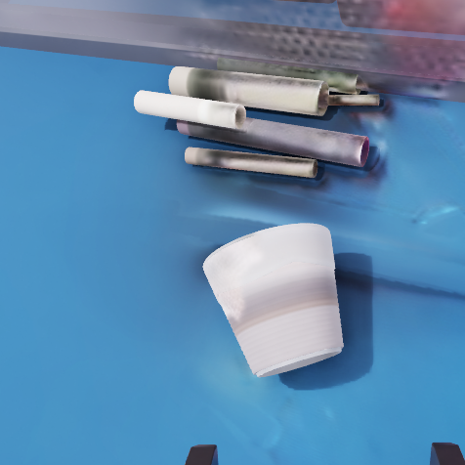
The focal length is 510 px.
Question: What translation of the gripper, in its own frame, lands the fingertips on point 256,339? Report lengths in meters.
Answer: It's 0.033 m left, 0.012 m down and 0.099 m forward in the gripper's frame.

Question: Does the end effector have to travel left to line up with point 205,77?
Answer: yes

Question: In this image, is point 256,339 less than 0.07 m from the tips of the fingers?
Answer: no

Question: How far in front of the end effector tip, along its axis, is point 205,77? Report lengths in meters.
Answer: 0.287 m in the pointing direction.

